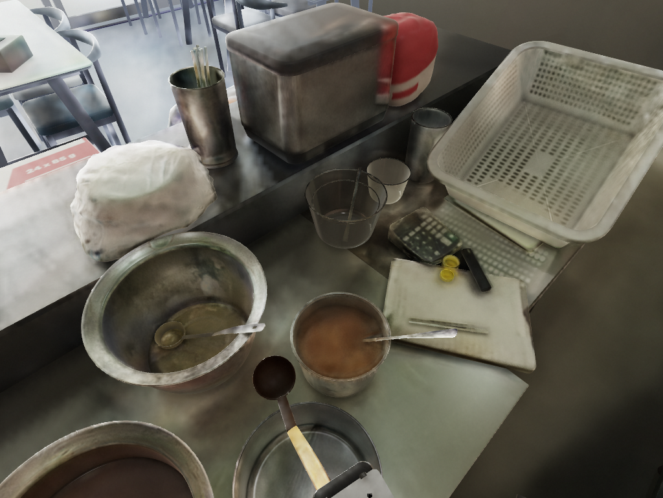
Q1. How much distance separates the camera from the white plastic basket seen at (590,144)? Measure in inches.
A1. approximately 37.4 in

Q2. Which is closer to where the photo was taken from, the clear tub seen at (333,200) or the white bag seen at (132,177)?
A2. the white bag

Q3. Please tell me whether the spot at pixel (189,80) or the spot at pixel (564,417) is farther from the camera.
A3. the spot at pixel (564,417)

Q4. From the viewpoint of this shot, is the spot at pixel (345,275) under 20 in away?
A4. no

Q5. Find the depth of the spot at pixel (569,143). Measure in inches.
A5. approximately 37.9 in

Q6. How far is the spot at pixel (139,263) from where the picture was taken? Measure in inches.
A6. approximately 25.2 in

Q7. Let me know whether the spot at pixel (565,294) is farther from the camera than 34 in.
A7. yes

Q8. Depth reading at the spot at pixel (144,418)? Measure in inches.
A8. approximately 24.1 in

